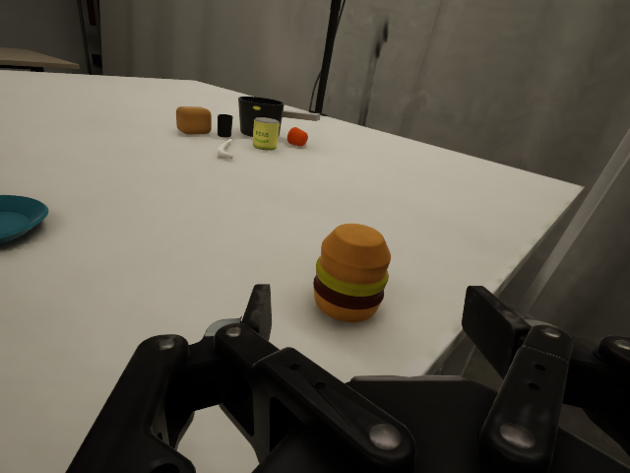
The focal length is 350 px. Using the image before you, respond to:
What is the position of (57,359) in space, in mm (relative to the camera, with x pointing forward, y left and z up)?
(193, 142, -68)

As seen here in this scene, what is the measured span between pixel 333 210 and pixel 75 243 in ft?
0.875

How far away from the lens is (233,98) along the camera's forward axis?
48.01 inches

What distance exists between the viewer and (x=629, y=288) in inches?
50.47

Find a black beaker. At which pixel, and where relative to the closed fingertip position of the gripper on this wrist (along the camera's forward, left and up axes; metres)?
(224, 132), offset (0.519, 0.200, 0.230)

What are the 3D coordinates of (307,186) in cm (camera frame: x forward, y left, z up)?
(49.9, 1.1, 7.1)

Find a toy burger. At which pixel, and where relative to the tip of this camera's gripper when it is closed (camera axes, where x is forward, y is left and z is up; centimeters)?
(359, 257), offset (6.0, -0.6, 1.2)

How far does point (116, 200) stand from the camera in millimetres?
379

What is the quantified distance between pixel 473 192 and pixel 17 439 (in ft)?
1.978

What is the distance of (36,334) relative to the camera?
20.6 cm

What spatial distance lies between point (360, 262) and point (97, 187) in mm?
337

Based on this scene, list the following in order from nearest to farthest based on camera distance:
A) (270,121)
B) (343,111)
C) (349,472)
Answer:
(349,472), (270,121), (343,111)

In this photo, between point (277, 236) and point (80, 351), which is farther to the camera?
point (277, 236)

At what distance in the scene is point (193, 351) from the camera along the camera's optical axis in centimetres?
10.7

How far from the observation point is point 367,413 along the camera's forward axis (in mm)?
71

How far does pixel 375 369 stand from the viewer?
0.216 meters

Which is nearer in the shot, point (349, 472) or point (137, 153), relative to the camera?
point (349, 472)

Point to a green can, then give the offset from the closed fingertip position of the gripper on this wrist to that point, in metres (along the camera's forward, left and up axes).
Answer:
[270, 141], offset (0.471, 0.105, 0.199)

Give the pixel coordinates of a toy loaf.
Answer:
(198,124)

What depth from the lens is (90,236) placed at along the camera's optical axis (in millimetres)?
308

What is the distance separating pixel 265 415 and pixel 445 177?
2.050ft
